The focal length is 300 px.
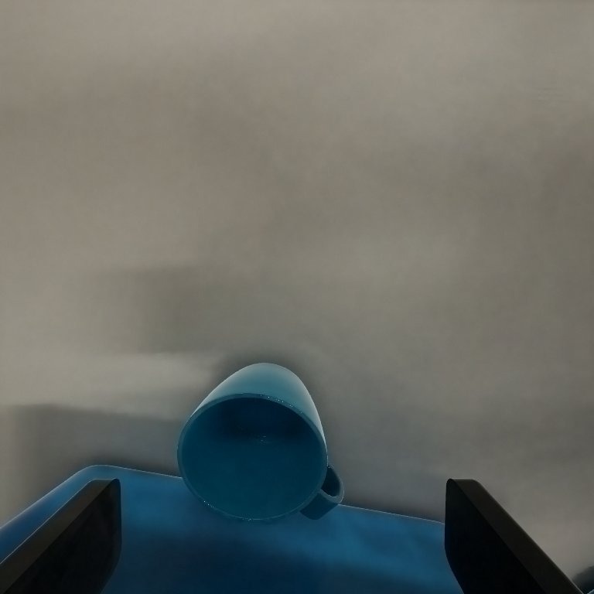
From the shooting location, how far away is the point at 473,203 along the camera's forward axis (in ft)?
0.42

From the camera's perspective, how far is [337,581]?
0.12m

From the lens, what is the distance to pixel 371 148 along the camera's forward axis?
0.414 ft

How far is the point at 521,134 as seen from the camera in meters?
0.12

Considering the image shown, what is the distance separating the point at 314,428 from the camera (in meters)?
0.11

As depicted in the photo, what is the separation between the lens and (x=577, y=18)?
0.11 meters

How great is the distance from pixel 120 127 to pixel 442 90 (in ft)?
0.45

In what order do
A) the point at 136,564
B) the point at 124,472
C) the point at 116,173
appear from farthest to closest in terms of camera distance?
1. the point at 124,472
2. the point at 116,173
3. the point at 136,564

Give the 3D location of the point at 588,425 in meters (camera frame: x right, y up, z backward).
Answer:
(0.148, -0.065, -0.150)

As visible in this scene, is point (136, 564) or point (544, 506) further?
point (544, 506)

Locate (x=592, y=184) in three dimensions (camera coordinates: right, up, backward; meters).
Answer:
(0.126, 0.048, -0.126)

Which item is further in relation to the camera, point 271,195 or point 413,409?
point 413,409

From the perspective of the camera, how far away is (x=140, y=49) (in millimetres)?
121

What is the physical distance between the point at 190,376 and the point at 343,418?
0.08 meters

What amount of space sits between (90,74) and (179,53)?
39 millimetres

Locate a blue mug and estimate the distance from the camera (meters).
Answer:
(266,431), 0.154 meters

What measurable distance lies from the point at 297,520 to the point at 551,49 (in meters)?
0.23

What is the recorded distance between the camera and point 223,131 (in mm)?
127
